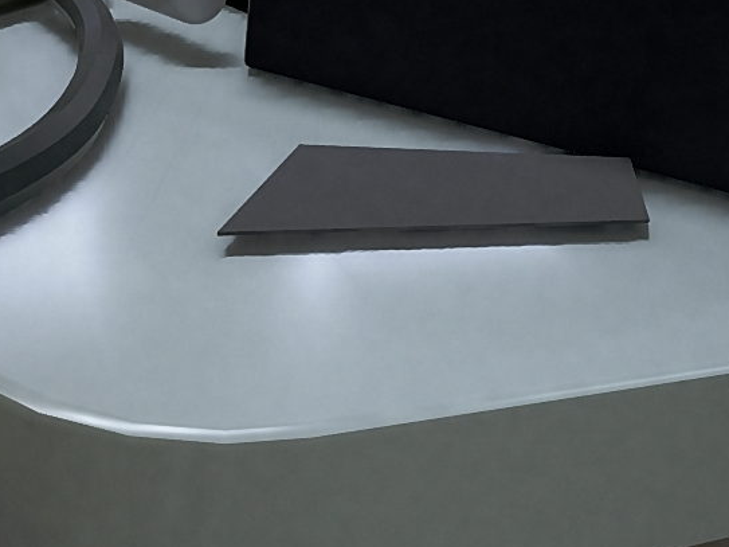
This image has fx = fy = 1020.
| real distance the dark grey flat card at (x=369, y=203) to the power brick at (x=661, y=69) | 53 millimeters |
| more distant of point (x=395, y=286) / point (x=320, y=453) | point (x=395, y=286) |
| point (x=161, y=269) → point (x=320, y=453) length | 32 millimeters |
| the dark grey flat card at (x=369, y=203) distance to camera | 126 millimeters |
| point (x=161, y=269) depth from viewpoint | 109 millimeters |
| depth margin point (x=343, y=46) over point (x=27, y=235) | 57 millimeters |
